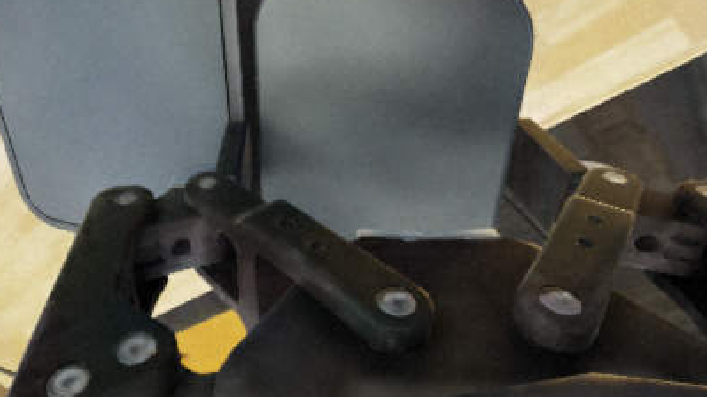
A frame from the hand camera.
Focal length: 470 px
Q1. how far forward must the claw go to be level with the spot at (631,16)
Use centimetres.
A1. 21.0

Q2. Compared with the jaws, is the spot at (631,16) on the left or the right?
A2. right

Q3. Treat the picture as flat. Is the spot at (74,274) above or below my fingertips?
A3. below

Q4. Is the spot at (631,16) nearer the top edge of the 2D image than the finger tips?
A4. yes

